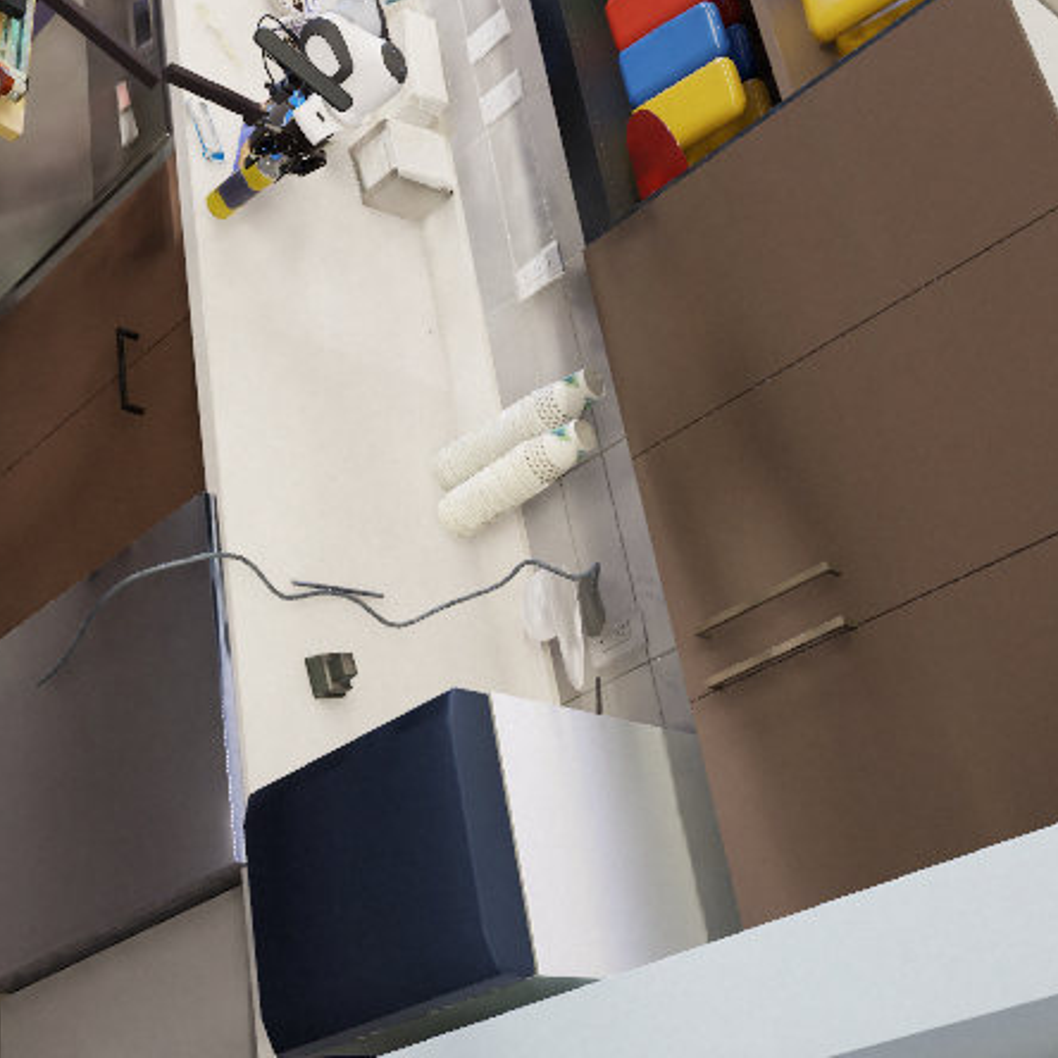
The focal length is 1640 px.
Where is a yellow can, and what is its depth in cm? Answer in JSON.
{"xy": [260, 175], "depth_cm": 283.1}
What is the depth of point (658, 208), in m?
2.438
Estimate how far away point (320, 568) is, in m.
2.712
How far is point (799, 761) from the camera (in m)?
2.039
